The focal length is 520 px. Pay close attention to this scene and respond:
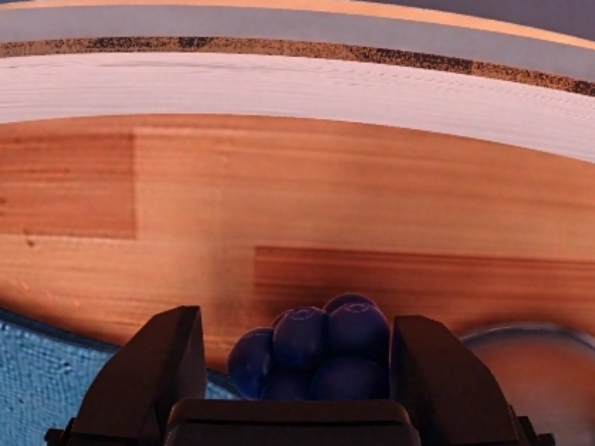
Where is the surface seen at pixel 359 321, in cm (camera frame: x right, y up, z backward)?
(1.4, -2.1, -11.2)

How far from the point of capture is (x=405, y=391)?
0.333ft

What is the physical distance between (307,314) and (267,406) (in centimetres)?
6.4

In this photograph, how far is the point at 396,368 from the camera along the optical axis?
114 mm

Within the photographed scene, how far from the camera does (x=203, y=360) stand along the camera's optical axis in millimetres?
125

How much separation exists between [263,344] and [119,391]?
0.041 metres

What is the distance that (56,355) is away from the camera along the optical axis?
0.453 ft

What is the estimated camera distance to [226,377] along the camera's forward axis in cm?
14.9

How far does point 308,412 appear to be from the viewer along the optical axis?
5.4 cm

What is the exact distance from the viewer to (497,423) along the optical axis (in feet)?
0.260

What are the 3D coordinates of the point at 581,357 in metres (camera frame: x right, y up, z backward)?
(0.086, -0.040, -0.138)

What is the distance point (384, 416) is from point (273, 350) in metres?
0.070

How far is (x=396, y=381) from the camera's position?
0.114 meters

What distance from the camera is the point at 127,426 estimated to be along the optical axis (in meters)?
0.080

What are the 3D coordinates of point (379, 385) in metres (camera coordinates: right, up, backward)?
(0.017, -0.034, -0.106)
